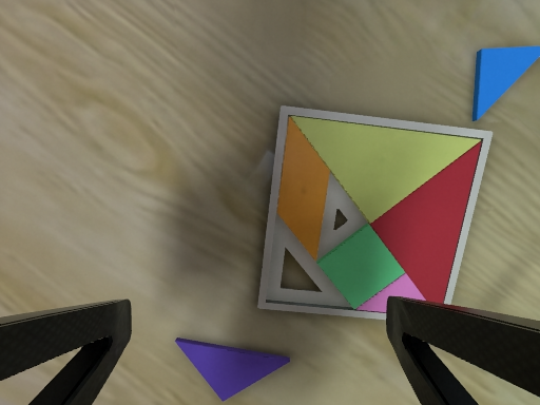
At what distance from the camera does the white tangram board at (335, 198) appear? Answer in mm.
124 mm
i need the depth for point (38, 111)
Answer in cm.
11.8 cm
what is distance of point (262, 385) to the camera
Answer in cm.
14.2 cm
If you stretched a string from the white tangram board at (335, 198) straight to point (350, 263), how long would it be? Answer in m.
0.042 m
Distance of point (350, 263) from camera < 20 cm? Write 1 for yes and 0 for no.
1
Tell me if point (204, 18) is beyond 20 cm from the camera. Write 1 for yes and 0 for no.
0
